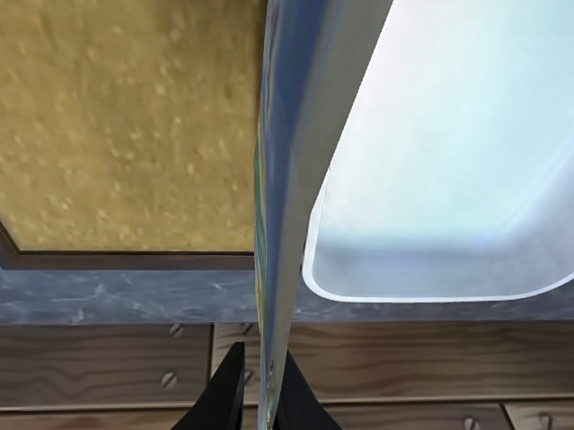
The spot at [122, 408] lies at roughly 0.398 m from the camera.
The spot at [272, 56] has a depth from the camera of 0.069 m.
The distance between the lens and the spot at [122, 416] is 0.392 m.
